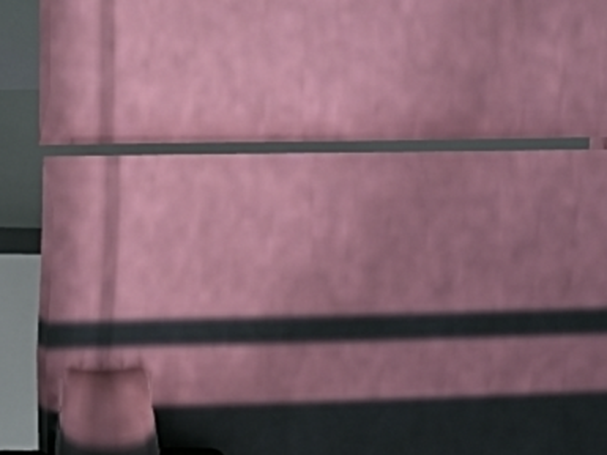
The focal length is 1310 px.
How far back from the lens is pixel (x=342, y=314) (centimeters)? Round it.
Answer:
16
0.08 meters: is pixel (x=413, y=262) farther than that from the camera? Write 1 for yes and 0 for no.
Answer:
1
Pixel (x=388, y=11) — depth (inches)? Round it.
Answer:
6
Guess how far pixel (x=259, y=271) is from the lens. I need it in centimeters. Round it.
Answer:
16
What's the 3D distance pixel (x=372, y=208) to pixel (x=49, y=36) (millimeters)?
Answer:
44
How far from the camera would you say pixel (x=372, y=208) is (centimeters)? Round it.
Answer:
16
